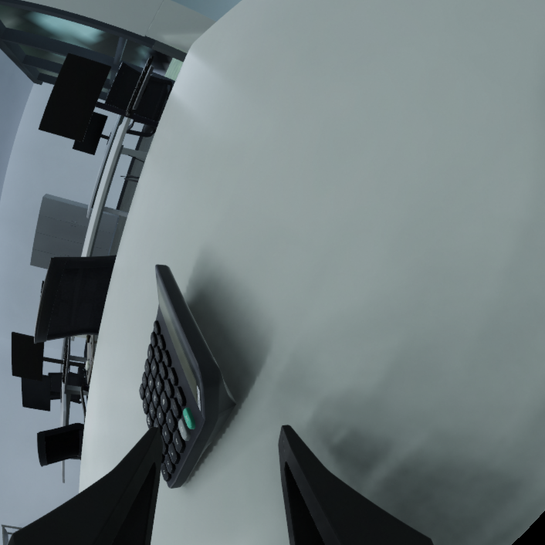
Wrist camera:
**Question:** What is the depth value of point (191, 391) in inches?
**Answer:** approximately 6.4 inches

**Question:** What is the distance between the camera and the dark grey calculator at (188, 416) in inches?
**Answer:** approximately 6.2 inches

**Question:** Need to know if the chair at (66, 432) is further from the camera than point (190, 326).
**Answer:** yes

